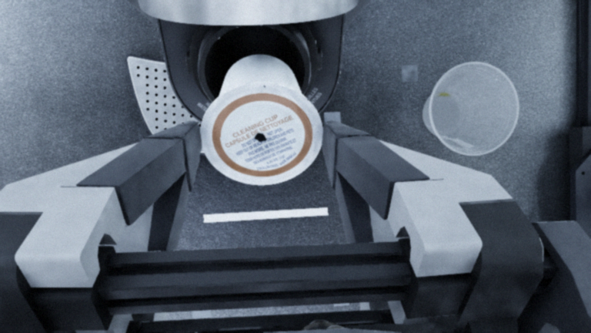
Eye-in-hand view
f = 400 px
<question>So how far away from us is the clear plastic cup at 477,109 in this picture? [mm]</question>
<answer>The clear plastic cup at 477,109 sits about 477 mm away.</answer>
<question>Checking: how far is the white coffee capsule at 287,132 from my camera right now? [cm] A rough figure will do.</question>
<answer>That's 17 cm.</answer>
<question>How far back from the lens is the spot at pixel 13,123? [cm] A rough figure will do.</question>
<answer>It's 46 cm away.</answer>
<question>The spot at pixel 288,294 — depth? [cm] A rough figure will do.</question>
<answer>It's 9 cm away.</answer>
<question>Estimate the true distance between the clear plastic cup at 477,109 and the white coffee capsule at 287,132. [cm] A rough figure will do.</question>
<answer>Estimated: 38 cm.</answer>
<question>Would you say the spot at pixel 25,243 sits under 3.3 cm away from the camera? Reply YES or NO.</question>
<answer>NO</answer>
